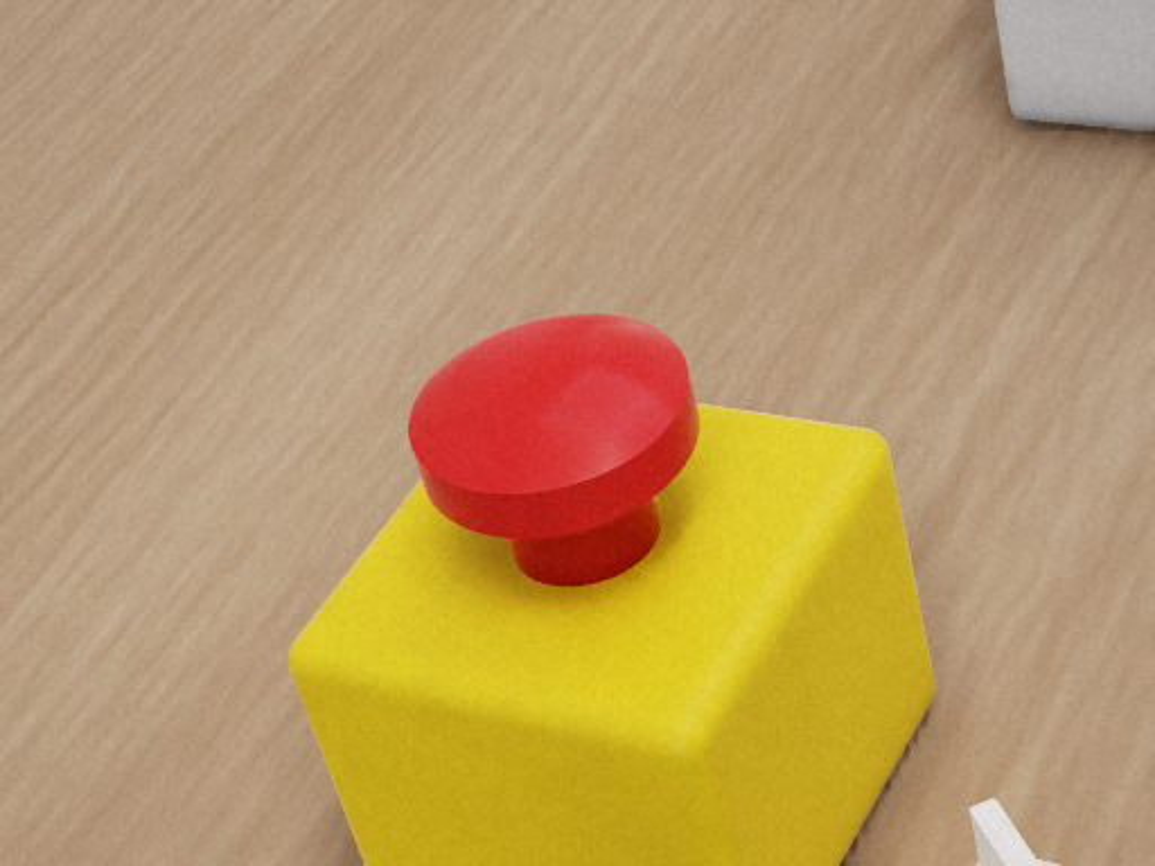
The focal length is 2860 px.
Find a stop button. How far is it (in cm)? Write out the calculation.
Position in the image: (531, 625)
Opposite edges: (333, 589), (918, 589)
Size in pixels = 918 - 333 = 585 px
True size ≈ 8.7 cm
Distance from the camera = focal length * true size / size in pixels = 2860 * 8.7 / 585 = 42.5 cm
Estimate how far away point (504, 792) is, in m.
0.402
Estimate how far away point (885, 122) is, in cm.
58.3
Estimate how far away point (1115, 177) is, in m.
0.550
